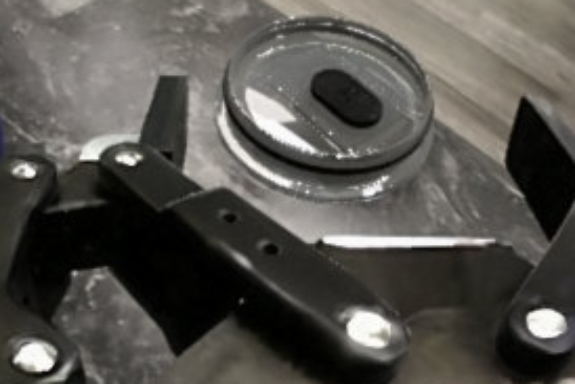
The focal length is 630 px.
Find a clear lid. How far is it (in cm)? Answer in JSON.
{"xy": [361, 116], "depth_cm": 22.8}
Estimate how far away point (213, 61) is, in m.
0.28
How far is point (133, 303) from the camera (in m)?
0.19
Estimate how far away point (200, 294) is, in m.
0.10
